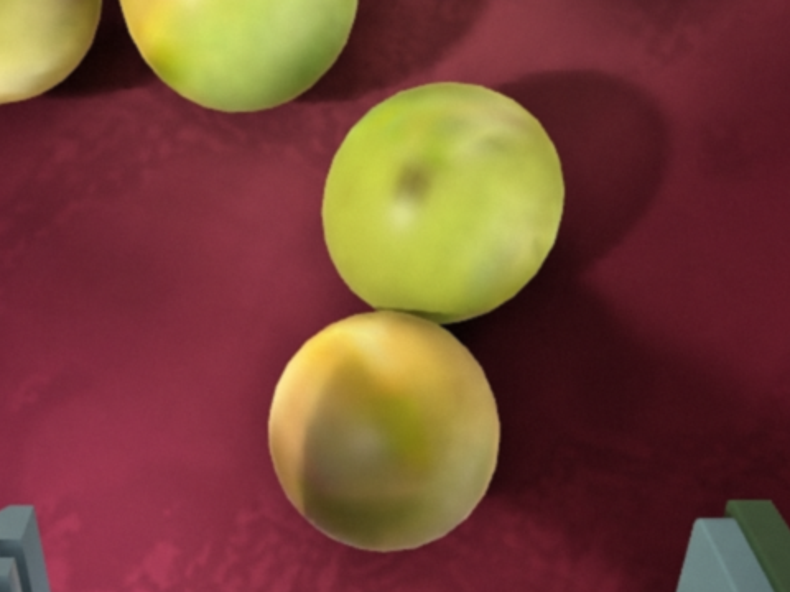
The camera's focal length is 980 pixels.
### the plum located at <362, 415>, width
2.9cm.

